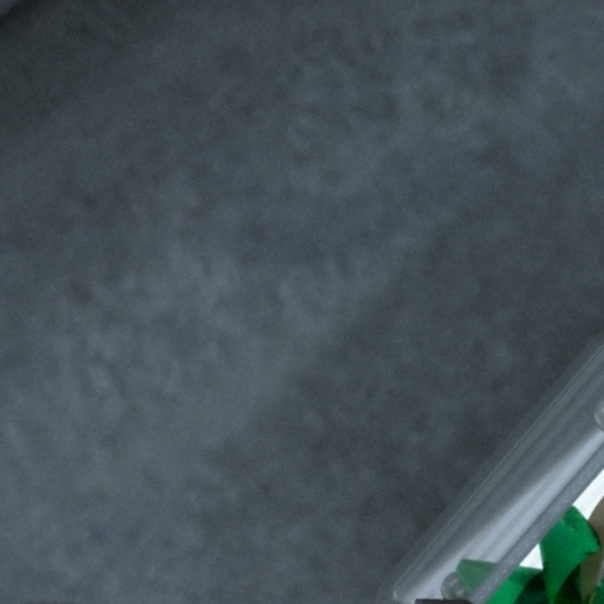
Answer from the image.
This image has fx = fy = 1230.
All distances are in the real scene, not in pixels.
The straight-line distance between point 402,338 and point 299,82 is 60 millimeters.
The camera's distance to point 452,212 comes out to 261 millimeters.
Point 402,338 is at a depth of 269 millimeters.
Along the camera's viewing axis, point 173,555 is 278 millimeters out.
